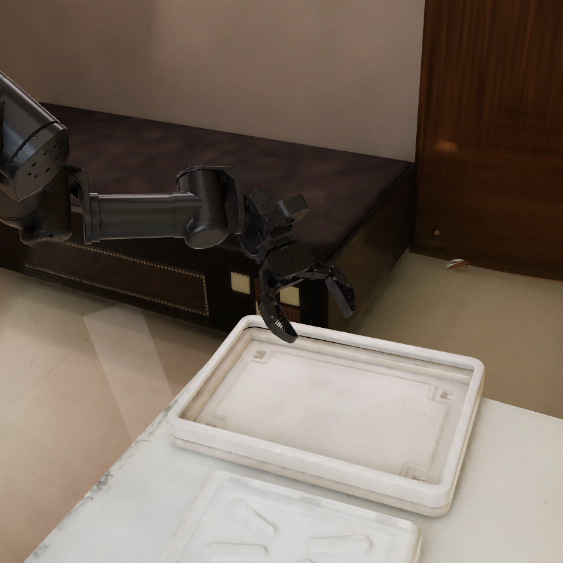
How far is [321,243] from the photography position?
8.076ft

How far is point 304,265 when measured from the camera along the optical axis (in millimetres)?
1216

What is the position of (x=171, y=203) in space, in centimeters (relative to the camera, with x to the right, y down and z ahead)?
(-17.7, -12.5, 119.5)

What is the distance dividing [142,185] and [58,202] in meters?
1.813

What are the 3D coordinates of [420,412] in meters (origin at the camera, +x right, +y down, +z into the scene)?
(0.249, 0.234, 1.341)

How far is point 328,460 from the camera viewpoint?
119.0cm

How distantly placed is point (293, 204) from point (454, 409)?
0.499 m

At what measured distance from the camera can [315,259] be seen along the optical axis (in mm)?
1228

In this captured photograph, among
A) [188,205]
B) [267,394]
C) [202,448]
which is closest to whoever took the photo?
[188,205]

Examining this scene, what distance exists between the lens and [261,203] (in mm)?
1223

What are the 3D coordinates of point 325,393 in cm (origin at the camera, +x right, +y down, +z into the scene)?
(8.3, 21.0, 139.8)

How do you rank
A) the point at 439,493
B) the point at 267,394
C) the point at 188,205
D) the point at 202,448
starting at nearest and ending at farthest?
the point at 439,493 < the point at 188,205 < the point at 202,448 < the point at 267,394

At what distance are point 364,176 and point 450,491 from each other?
6.204 feet

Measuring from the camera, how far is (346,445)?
1282mm

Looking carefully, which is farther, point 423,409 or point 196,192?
point 423,409

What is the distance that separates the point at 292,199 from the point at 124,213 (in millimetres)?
267

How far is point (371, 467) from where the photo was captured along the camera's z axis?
1236mm

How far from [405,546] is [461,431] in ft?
0.896

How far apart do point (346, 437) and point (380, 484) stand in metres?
0.153

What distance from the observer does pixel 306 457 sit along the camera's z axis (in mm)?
1197

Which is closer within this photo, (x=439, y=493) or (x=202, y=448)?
(x=439, y=493)

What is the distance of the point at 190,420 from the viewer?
4.407ft

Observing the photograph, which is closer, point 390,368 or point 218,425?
point 218,425
